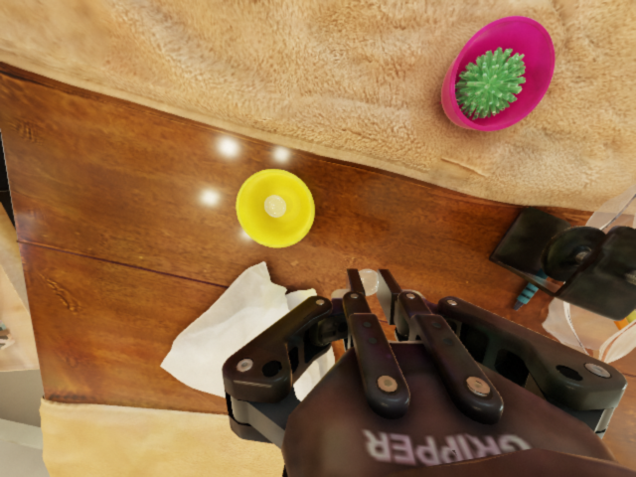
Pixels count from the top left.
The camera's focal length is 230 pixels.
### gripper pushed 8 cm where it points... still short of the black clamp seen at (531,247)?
no

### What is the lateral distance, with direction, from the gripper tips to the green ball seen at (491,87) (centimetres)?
Best guess: 7.2 cm right.

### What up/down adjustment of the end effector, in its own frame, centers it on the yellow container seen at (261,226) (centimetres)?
You'd move 3.2 cm up.

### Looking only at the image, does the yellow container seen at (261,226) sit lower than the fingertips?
No.

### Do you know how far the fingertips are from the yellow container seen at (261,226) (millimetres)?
99 mm.

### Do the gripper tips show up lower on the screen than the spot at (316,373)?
No.

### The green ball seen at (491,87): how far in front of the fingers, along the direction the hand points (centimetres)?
Approximately 1.1 cm.

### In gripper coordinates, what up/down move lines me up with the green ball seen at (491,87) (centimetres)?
Move the gripper 12.7 cm up.

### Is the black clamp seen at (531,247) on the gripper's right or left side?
Hmm, right.

